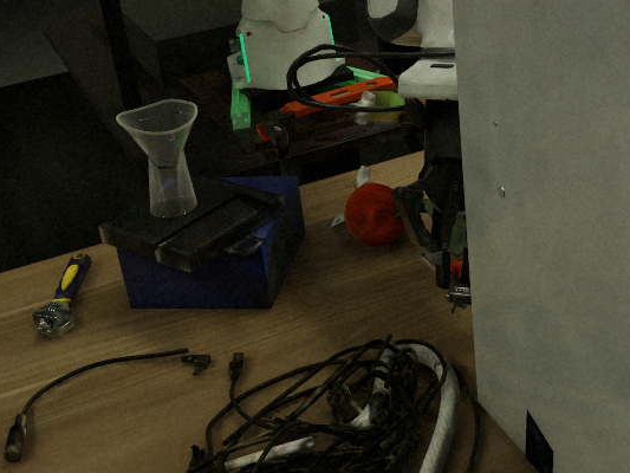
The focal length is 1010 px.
Q1. distance camera the black cable at 12,441
In cm, please. Roughly is fine.
A1. 95

Q2. Relative to the camera, is the clear cup at 157,128 nearer than the spot at 624,170? Write 1 for yes and 0 for no.
A2. 0

Q3. Would you say the spot at 602,238 is behind the black rectangular slab at 225,208, depth-wise, from the camera's view? Write 1 for yes and 0 for no.
A3. 0

Q4. Is the spot at 629,351 at less than 100 cm from the camera? Write 1 for yes and 0 for no.
A4. 1

Q5. Based on this photo, what's the distance between the black rectangular slab at 225,208 and the clear cup at 157,128? In cm, please. Roughly is fine.
A5. 12

